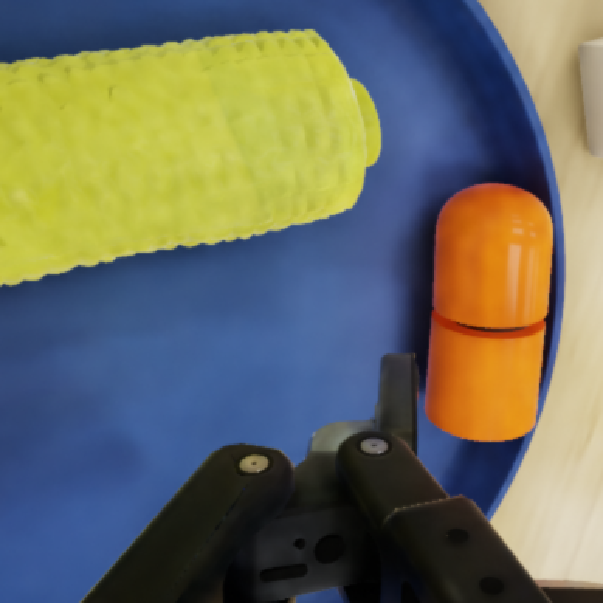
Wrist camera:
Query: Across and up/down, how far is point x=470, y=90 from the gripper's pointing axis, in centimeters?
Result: 1.1 left and 6.3 up
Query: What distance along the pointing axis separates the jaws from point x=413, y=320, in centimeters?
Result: 5.1
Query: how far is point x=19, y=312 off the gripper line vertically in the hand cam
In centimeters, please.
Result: 1.4 up
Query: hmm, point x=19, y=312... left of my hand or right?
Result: left
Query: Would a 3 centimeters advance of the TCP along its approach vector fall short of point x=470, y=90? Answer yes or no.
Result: yes
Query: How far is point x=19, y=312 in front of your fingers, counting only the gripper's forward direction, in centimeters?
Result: 1.0
